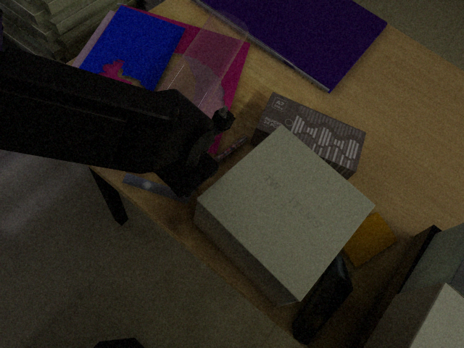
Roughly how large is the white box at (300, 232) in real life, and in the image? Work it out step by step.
Real size ≈ 24.2 cm
Edges: (239, 161), (352, 291)
Size in the image = √((352 − 239)² + (291 − 161)²) = 172 px
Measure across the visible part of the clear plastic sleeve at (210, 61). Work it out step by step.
Real size ≈ 8.6 cm
Edges: (187, 48), (226, 71)
Size in the image = √((226 − 187)² + (71 − 48)²) = 45 px
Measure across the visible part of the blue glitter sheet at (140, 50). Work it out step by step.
Real size ≈ 15.0 cm
Edges: (100, 36), (168, 61)
Size in the image = √((168 − 100)² + (61 − 36)²) = 72 px
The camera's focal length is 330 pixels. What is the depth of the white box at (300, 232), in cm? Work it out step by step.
Depth = focal length × real size ÷ size in the image = 330 × 24.2 ÷ 172 = 46.4 cm
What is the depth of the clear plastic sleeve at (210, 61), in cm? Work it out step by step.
Depth = focal length × real size ÷ size in the image = 330 × 8.6 ÷ 45 = 63.1 cm
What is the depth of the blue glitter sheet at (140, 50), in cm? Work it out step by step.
Depth = focal length × real size ÷ size in the image = 330 × 15.0 ÷ 72 = 68.8 cm
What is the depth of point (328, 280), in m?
0.482
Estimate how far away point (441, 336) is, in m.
0.371
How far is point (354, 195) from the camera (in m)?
0.498
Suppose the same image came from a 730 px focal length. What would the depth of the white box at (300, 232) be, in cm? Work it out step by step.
Depth = focal length × real size ÷ size in the image = 730 × 24.2 ÷ 172 = 102.7 cm
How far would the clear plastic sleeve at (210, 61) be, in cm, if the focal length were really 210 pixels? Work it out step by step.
Depth = focal length × real size ÷ size in the image = 210 × 8.6 ÷ 45 = 40.1 cm
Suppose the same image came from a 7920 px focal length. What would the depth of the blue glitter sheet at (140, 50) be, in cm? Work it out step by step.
Depth = focal length × real size ÷ size in the image = 7920 × 15.0 ÷ 72 = 1650.0 cm
